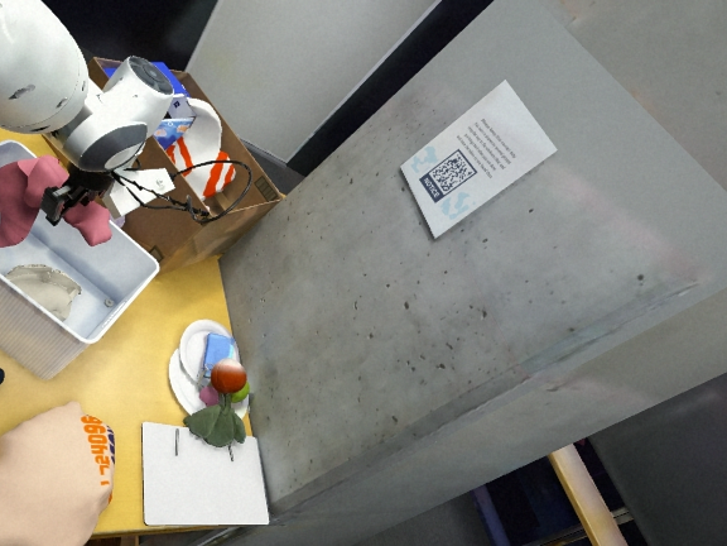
- What's the spatial distance between the pink cloth at <18, 200> and the white plate at <192, 353>? (Unit: meters) Reply in plain English.
- Around 0.521 meters, point to point.
- What's the spatial distance between the white board at <177, 484> and the point at <723, 293>? (Unit: meters) Reply in plain English.
- Around 1.031 meters, point to point.
- What's the spatial distance between the point at <29, 259> and the point at <54, 424>? (Unit: meters) Reply in plain English.
- Around 0.382 meters, point to point.
- What's the spatial distance between the point at <566, 56> and the point at <586, 400>? (Unit: meters) Reply in plain English.
- Around 0.711 meters, point to point.
- What's the spatial distance between the point at <222, 437> and the point at <552, 267>? (Unit: meters) Reply in plain English.
- Around 0.770 meters, point to point.
- Which sits closer to the camera, the white board at <177, 484> or the white plate at <192, 353>, in this frame? Reply in plain English.
- That would be the white board.
